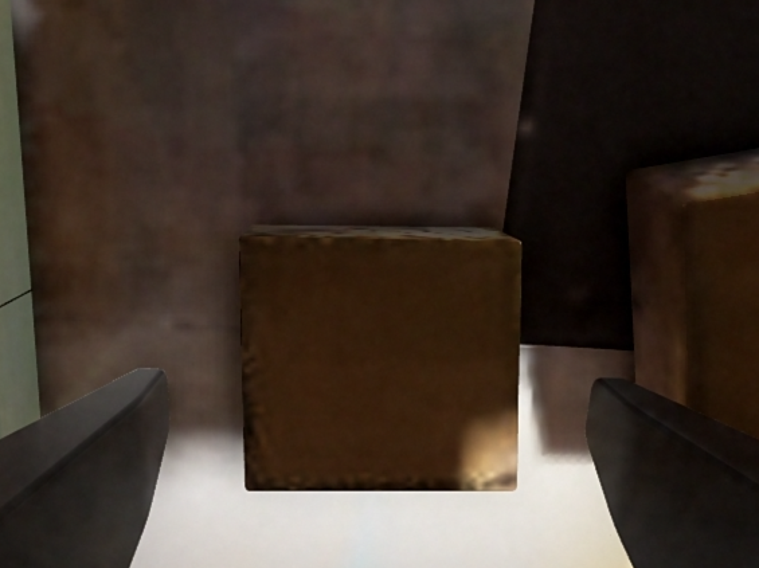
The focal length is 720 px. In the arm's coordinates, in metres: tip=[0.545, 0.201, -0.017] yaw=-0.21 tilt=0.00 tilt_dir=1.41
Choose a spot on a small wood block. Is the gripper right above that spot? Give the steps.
Small wood block: at (414, 376)
Where the gripper would land: (375, 382)
Offset right in the picture ≈ 0.007 m
Offset up in the picture ≈ 0.001 m
Picture right, in the arm's axes = (cos(yaw), sin(yaw)) = (cos(-0.21), sin(-0.21)) = (0.978, -0.208)
Picture up, in the arm's axes = (-sin(yaw), cos(yaw)) = (0.208, 0.978)
Move = offset right * picture right + offset up * picture up = 0.007 * (0.978, -0.208) + 0.001 * (0.208, 0.978) = (0.007, 0.000) m
New position = tip + move = (0.545, 0.201) + (0.007, 0.000) = (0.552, 0.201) m
Length of the move = sqrt(0.007^2 + 0.000^2) = 0.007 m
Lined up (within 0.02 m)? 0.007 < 0.02, so yes
